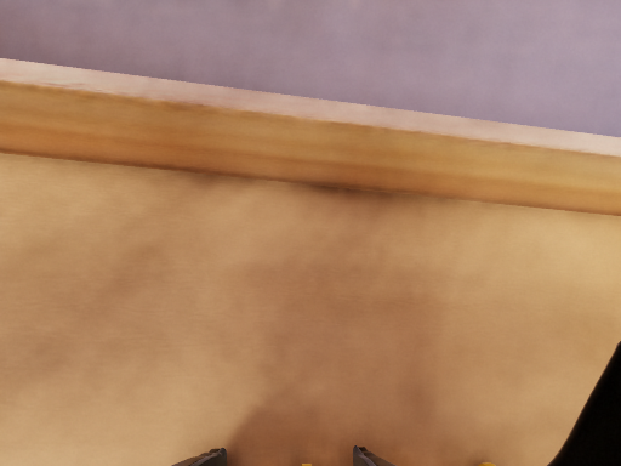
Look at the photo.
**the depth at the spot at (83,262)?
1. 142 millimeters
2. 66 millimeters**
1. 142 millimeters

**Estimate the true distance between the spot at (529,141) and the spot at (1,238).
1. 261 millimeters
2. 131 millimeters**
1. 261 millimeters

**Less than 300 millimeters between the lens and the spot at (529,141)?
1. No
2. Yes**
2. Yes

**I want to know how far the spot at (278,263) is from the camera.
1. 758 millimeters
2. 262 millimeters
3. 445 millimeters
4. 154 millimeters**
4. 154 millimeters

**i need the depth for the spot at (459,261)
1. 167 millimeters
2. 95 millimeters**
1. 167 millimeters

